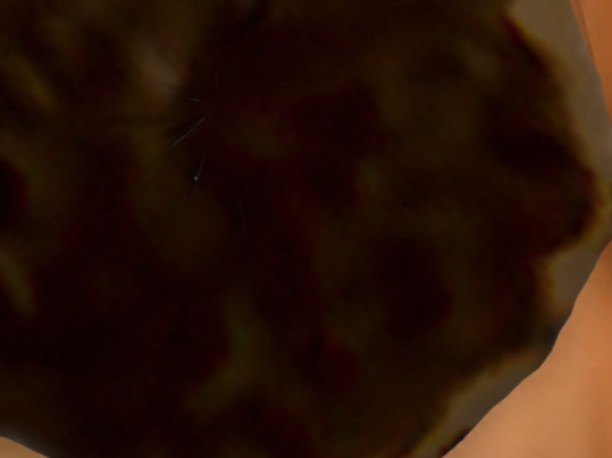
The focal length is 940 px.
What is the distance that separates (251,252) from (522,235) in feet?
0.076

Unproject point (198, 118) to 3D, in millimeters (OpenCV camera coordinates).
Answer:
(-9, -9, 80)

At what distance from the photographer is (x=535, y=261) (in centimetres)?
8.0

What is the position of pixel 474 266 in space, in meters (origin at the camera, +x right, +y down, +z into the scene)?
(0.014, 0.003, 0.080)

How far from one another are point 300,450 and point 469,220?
2.4cm

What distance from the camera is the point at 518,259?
80 millimetres

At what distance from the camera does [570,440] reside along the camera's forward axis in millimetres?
119

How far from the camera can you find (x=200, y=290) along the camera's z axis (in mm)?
80

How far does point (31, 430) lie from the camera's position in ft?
0.268

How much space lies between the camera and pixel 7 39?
0.081 meters

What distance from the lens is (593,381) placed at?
0.119 m

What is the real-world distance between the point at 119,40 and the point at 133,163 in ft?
0.035

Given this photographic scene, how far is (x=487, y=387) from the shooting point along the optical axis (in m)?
0.080

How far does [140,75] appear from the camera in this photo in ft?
0.265

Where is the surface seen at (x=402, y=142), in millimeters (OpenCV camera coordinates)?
(8, -7, 80)

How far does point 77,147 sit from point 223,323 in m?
0.020
